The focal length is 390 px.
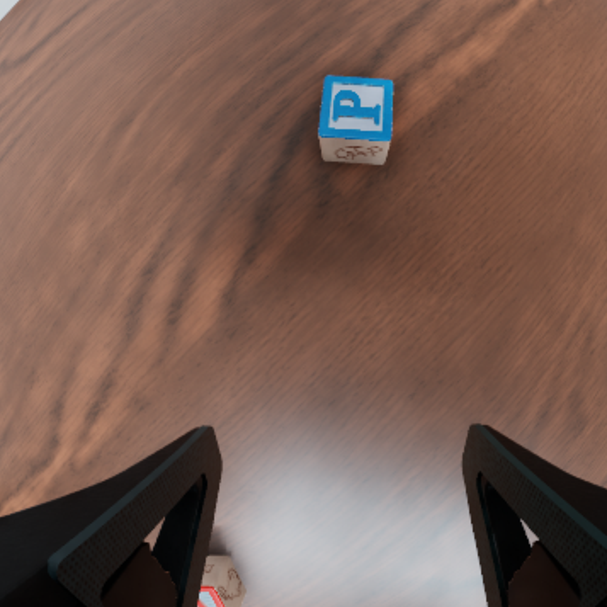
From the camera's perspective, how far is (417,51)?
6.61 inches

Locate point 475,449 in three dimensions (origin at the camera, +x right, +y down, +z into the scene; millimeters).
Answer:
(39, 37, 82)

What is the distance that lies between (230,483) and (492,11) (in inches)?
12.03

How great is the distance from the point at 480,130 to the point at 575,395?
14.8 cm

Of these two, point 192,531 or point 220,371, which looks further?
point 220,371

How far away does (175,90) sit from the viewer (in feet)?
0.606

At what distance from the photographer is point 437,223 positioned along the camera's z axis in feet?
0.556

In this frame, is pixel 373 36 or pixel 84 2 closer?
pixel 373 36

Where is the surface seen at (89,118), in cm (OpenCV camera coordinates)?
(-13.5, -10.6, 19.2)

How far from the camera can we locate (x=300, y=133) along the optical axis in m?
0.176

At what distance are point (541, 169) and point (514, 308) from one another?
74mm

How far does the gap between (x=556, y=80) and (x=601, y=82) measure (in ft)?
0.118

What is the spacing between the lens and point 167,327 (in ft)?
0.611

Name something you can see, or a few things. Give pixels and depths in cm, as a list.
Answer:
- blue block (351, 99): 14.3 cm

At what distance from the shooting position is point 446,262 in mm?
169

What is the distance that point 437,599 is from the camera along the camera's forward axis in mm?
173

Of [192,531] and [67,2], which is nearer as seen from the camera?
[192,531]

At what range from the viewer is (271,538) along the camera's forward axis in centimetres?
18.3
